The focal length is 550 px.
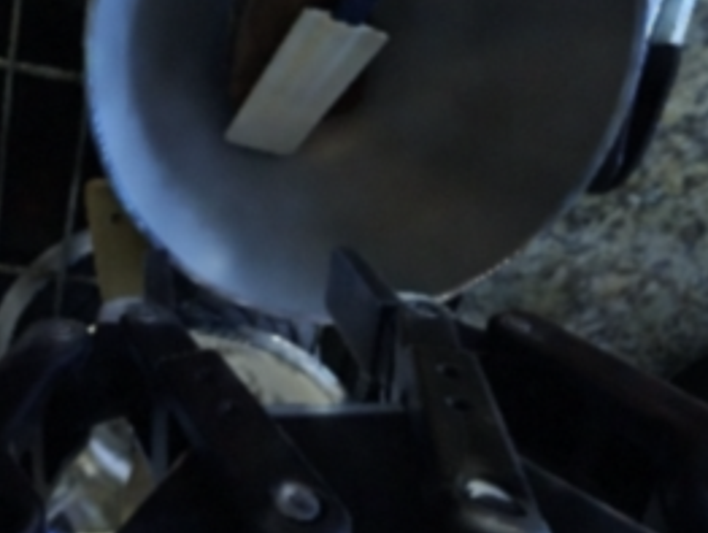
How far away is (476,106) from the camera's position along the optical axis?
290mm

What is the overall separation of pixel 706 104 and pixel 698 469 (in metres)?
0.414

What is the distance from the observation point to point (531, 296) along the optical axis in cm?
47.2

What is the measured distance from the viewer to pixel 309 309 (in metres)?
0.232

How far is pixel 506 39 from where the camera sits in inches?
10.70

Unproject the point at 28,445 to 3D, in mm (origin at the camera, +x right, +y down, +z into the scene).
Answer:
(-55, 30, 84)

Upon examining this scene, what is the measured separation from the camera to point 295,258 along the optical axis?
0.849ft

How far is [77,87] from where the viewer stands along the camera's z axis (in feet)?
0.922

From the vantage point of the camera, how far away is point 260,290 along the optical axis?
8.96 inches

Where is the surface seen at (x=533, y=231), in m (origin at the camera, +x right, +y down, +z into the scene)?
(0.062, -0.016, 0.249)

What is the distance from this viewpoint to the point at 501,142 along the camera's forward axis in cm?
27.3

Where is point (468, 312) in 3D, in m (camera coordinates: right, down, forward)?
(0.070, 0.029, 0.459)

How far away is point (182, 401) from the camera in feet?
0.290
